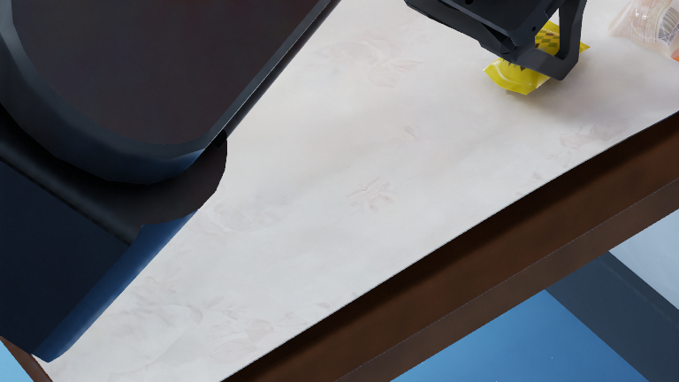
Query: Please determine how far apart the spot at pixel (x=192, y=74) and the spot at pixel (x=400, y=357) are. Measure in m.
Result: Roughly 0.420 m
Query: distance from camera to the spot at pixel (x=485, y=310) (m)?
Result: Roughly 1.083 m
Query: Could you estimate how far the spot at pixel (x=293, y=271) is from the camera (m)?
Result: Roughly 0.995 m
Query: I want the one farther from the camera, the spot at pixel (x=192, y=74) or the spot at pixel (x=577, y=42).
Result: The spot at pixel (x=577, y=42)
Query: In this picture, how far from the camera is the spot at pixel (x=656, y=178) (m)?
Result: Roughly 1.050 m
